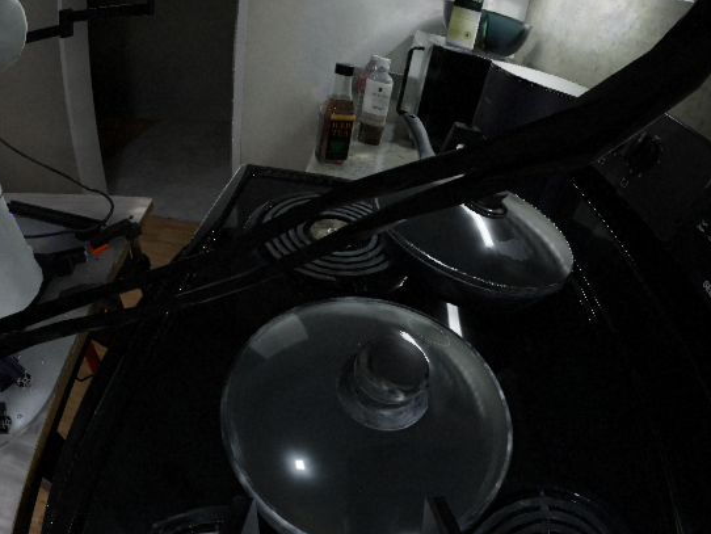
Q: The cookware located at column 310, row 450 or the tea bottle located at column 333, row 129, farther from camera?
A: the tea bottle
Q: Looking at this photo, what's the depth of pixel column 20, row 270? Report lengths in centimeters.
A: 36.5cm
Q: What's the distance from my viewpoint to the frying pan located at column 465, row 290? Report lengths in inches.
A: 14.9in
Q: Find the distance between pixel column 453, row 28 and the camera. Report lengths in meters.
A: 0.859m
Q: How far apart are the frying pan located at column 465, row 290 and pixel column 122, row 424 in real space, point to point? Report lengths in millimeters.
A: 340mm
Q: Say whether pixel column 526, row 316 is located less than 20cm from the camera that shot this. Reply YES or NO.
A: NO
